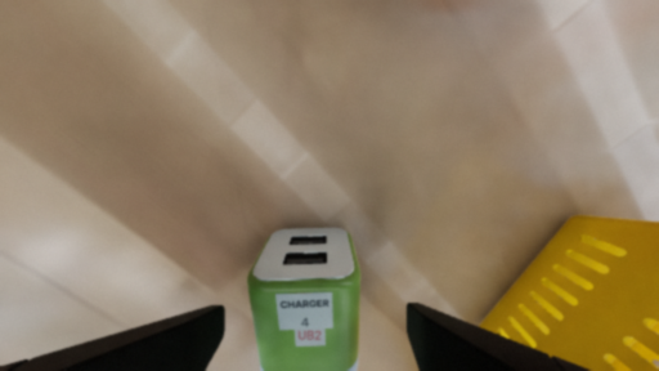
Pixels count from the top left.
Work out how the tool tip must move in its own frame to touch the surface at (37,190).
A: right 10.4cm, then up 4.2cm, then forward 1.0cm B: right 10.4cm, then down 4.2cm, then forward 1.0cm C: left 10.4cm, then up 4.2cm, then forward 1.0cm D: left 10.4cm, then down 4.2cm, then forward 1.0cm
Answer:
C
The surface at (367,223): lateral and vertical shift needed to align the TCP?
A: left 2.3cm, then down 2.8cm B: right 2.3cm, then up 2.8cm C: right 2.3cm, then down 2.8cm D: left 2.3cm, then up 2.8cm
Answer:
B
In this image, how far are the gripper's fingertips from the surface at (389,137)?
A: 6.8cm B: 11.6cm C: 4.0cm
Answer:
A
